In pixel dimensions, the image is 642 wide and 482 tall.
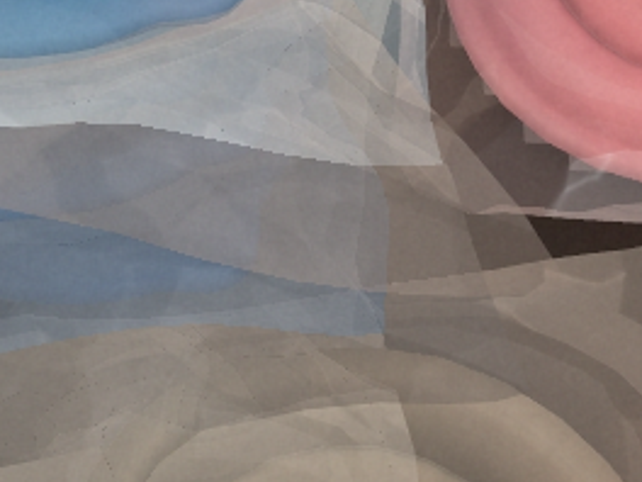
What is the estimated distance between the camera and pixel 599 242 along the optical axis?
1.550ft

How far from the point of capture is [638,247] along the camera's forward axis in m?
0.472

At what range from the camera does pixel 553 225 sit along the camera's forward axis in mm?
474

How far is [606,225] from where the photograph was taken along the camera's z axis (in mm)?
476
